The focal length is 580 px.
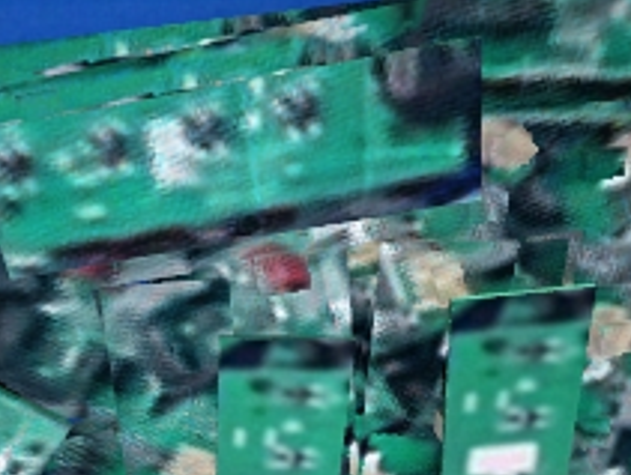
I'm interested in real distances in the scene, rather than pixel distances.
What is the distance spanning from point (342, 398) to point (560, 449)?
0.156 ft

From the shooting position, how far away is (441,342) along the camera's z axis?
0.12 metres

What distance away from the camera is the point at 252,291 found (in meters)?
0.12

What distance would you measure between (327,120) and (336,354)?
4.3 centimetres

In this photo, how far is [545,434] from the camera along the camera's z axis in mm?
126

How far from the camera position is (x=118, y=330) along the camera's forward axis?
0.11 m

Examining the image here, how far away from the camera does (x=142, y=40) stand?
113 mm

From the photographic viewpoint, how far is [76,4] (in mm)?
110

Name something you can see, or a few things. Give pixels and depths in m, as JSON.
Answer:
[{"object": "green circuit board", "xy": [282, 392], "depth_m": 0.112}]

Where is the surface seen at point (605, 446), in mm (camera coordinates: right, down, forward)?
(60, 47, 137)

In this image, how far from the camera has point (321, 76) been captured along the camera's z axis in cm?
9.8

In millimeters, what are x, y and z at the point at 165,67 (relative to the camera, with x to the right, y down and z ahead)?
(-27, -29, 100)

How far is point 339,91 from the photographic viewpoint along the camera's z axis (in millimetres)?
99
